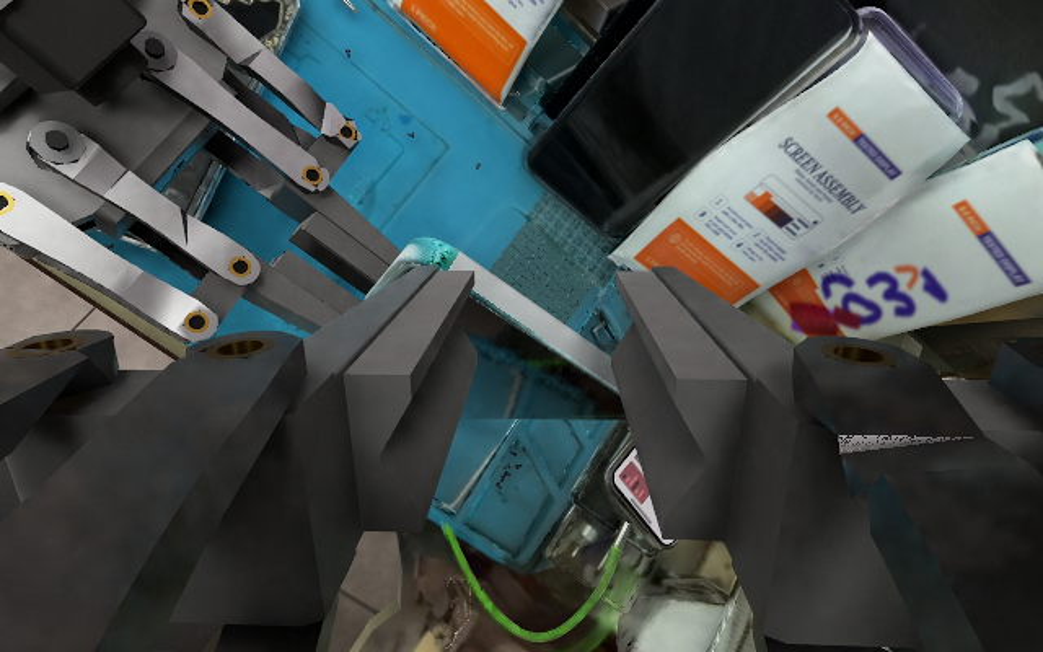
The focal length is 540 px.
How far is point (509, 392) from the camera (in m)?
0.196
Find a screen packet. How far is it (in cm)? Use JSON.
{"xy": [721, 232], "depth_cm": 30.1}
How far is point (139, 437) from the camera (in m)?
0.035
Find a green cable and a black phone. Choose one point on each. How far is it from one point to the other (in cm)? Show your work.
Green cable: at (457, 550), depth ≈ 29.3 cm
Black phone: at (704, 83), depth ≈ 26.5 cm
Gap in the image plane ≈ 27.3 cm
Depth gap = 29.3 - 26.5 = 2.8 cm
Distance = sqrt(gap in the image plane^2 + depth gap^2) = sqrt(27.3^2 + 2.8^2) = 27.4 cm
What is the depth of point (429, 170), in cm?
30.9
